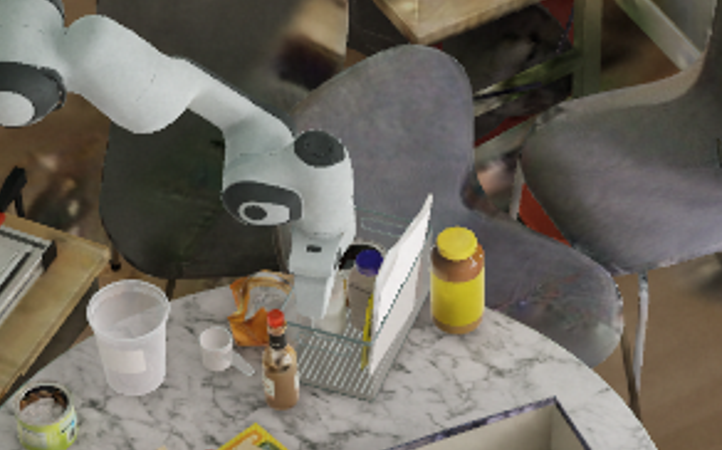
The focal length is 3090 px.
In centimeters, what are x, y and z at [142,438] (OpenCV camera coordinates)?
(-31.0, 30.3, 439.8)

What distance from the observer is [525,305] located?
4.939m

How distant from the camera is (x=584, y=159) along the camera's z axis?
203.30 inches

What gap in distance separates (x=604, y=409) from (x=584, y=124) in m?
0.899

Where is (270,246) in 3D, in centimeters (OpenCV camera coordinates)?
(-14.7, 3.4, 503.6)

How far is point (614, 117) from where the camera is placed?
17.123 ft

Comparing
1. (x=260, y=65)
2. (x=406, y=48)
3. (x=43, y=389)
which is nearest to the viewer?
(x=43, y=389)

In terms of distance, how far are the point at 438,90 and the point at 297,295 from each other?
752 mm

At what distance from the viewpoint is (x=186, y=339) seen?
4.529 metres

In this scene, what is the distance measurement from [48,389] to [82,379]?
0.086m

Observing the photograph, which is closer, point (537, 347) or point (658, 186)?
point (537, 347)

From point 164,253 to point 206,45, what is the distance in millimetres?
421

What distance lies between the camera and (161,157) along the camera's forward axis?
520.7cm

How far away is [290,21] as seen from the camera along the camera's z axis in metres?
5.218

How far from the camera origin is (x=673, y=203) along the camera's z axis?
5.096 m

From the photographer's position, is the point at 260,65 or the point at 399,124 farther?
the point at 260,65

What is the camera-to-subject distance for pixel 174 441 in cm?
439.3
